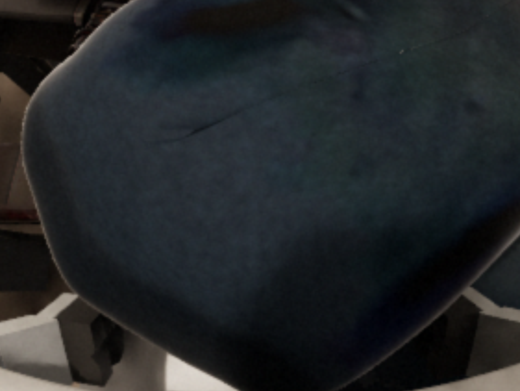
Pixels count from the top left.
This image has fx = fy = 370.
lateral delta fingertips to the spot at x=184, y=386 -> I'd say 26 millimeters left.
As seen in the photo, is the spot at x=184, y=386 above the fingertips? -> No.
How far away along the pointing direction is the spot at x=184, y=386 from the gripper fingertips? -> It's 6 millimeters.
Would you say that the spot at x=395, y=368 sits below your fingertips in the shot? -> Yes.
